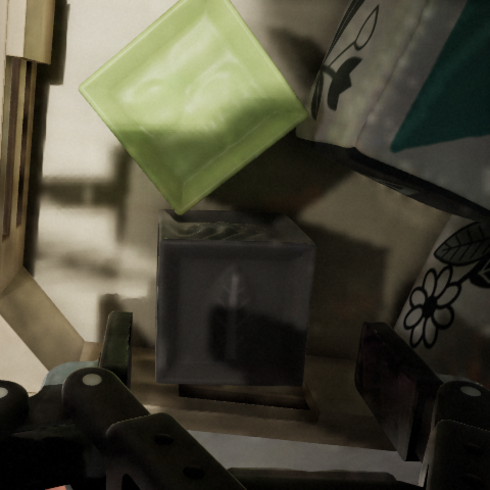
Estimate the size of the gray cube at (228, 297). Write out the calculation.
Real size ~ 5.4 cm
Edge pixels: (156, 295), (311, 300)
Size in pixels = sqrt((311 - 156)**2 + (300 - 295)**2) = 155 px
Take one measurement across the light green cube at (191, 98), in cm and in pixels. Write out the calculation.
Real size ~ 5.3 cm
Edge pixels: (126, 150), (261, 45)
Size in pixels = sqrt((261 - 126)**2 + (150 - 45)**2) = 171 px
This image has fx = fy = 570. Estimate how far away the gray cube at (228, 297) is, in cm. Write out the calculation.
Depth = focal length * real size / size in pixels = 570 * 5.4 / 155 = 19.9 cm
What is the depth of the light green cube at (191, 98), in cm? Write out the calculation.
Depth = focal length * real size / size in pixels = 570 * 5.3 / 171 = 17.7 cm
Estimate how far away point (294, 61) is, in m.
0.227
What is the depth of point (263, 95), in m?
0.182
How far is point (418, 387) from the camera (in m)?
0.130
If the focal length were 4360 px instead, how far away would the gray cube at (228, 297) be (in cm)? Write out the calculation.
Depth = focal length * real size / size in pixels = 4360 * 5.4 / 155 = 151.9 cm
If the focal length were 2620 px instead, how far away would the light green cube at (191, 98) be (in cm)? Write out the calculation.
Depth = focal length * real size / size in pixels = 2620 * 5.3 / 171 = 81.2 cm
